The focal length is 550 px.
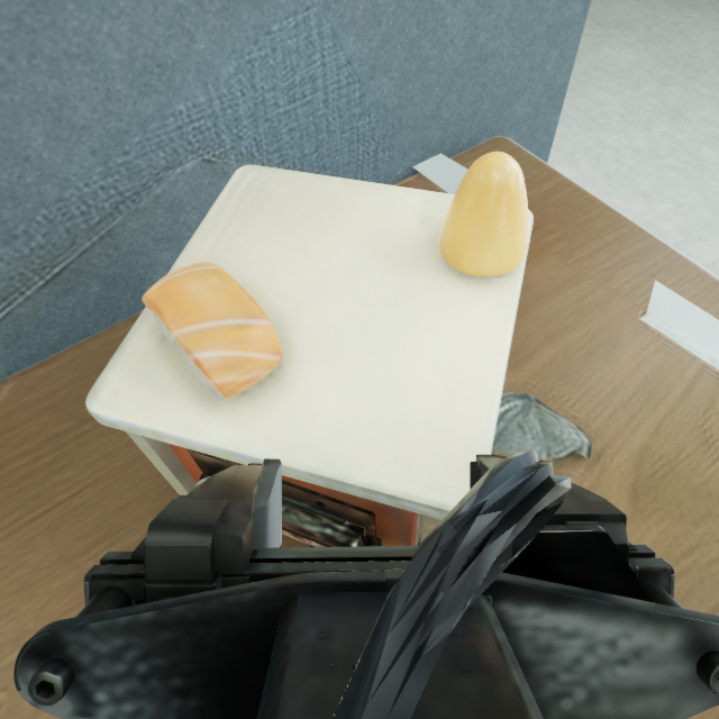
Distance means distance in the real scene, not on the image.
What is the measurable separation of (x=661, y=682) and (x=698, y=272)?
347 millimetres

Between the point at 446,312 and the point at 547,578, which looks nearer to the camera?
the point at 547,578

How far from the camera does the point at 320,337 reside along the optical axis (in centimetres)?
21.3

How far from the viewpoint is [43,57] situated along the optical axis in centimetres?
24.9

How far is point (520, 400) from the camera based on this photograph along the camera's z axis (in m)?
0.31

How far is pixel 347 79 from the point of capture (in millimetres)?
349

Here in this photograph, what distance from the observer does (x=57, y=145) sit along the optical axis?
0.910ft

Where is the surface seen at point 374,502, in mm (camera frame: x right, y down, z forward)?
(6, 53, 203)

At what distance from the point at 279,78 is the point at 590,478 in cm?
28.0

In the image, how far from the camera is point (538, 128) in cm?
50.2

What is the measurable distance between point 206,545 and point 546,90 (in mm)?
497

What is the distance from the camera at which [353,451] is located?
0.19 m

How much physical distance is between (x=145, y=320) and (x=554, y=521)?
181 mm

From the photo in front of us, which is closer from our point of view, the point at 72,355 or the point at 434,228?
the point at 434,228

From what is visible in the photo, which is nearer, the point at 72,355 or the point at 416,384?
the point at 416,384

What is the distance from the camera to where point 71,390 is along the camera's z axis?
0.33 metres

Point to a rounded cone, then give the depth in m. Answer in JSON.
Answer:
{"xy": [483, 197], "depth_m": 0.203}

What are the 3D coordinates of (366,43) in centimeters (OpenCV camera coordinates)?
(0.4, -19.4, 34.0)
